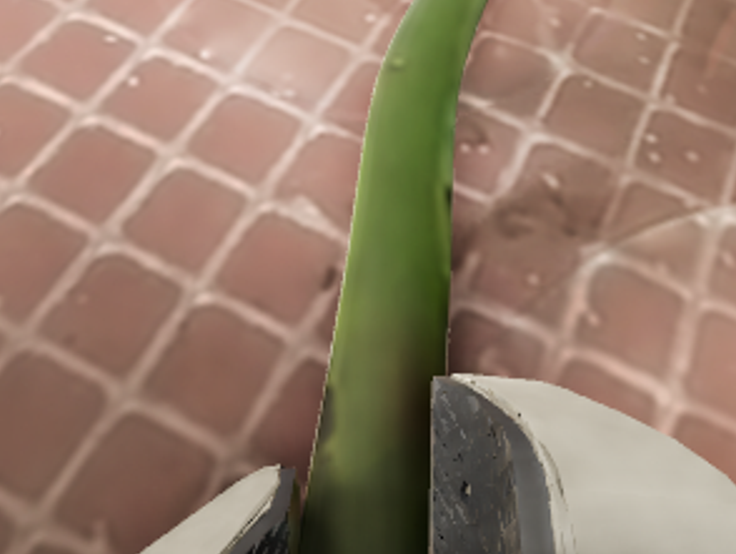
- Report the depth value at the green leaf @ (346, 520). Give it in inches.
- 3.0 inches
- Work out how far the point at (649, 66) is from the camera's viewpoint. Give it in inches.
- 4.6 inches
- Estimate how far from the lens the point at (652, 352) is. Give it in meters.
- 0.092 meters
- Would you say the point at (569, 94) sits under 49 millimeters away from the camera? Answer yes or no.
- No
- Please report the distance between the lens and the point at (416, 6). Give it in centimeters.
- 11.6 centimeters
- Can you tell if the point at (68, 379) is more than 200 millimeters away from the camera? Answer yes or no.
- No
